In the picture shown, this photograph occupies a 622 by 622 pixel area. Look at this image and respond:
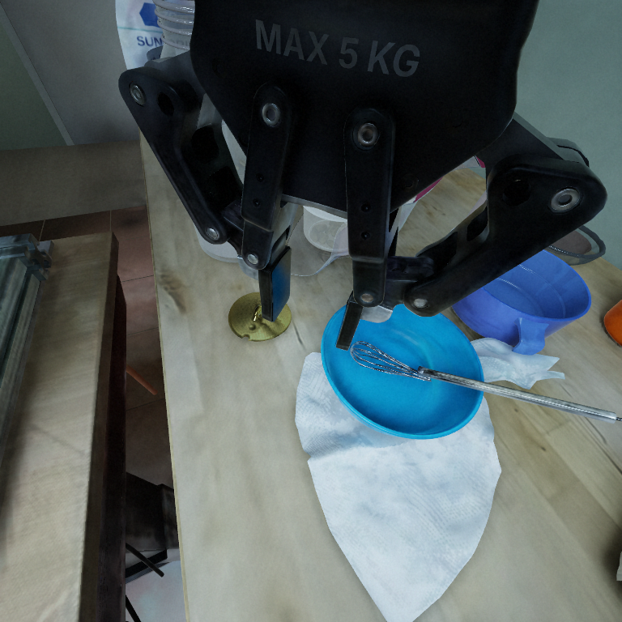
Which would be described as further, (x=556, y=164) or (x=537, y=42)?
(x=537, y=42)

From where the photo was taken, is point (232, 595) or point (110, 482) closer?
point (232, 595)

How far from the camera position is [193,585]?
15.4cm

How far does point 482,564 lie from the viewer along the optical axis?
168mm

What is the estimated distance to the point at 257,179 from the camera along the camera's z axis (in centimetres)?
8.8

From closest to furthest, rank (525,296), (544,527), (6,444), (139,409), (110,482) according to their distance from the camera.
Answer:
(544,527)
(6,444)
(110,482)
(525,296)
(139,409)

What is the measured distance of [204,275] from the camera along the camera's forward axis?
299mm

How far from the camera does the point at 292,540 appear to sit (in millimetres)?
169

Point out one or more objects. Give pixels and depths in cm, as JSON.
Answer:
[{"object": "small metal whisk", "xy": [482, 386], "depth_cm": 18.8}]

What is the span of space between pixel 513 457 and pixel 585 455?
57mm

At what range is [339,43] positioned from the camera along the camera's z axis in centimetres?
6.3

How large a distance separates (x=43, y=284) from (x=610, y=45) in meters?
0.709

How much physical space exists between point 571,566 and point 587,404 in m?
0.125

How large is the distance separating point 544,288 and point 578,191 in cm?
29.0

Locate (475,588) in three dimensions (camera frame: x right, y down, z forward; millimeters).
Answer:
(93, 157, 161)

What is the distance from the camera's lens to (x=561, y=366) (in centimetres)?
26.0

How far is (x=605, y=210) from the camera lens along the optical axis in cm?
36.6

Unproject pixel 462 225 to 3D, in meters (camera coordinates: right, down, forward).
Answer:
(0.053, -0.030, 0.099)
